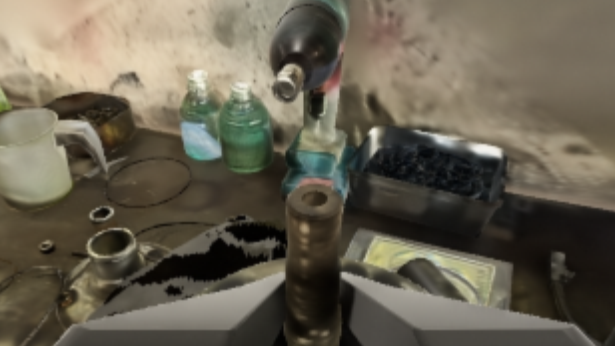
Query: how far is the point at x=166, y=295 from the cordless drill located at x=306, y=13 in real life
Result: 238 millimeters
Query: If I'm looking through this camera, how far away is the cordless drill located at x=306, y=13?
Result: 369 millimeters
Query: Need depth of the white measuring jug located at x=44, y=179 from the camera.
Result: 494 millimeters
